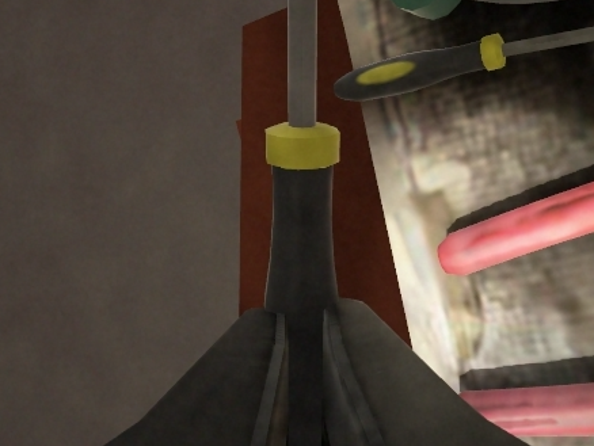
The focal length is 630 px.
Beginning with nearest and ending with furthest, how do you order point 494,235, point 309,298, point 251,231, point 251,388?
point 251,388, point 309,298, point 494,235, point 251,231

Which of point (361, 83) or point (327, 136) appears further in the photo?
point (361, 83)

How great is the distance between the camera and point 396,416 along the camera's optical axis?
0.042 meters

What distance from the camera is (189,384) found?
49 millimetres

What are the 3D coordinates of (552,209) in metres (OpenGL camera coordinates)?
(0.056, 0.003, -0.138)

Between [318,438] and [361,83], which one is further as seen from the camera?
[361,83]

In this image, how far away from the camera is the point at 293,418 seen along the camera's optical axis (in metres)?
0.074

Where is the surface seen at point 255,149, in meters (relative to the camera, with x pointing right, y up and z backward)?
(-0.038, 0.067, -0.576)

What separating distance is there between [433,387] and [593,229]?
0.103 metres

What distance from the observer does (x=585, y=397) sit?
13.7cm

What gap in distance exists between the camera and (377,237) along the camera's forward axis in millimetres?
510

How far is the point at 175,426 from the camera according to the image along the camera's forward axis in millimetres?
40

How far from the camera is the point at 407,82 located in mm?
157

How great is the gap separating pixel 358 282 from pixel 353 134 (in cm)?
12.2

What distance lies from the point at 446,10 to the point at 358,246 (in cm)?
37.7

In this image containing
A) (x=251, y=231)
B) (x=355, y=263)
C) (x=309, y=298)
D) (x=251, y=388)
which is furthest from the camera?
(x=251, y=231)

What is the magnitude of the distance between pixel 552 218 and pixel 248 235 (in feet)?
1.509

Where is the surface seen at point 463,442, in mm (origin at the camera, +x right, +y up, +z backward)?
(10, -13, -38)

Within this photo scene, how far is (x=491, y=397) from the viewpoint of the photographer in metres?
0.151

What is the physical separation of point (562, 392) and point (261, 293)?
45.2 centimetres

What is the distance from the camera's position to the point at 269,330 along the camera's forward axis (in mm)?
64

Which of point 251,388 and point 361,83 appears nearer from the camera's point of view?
point 251,388

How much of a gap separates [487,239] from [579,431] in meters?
0.046
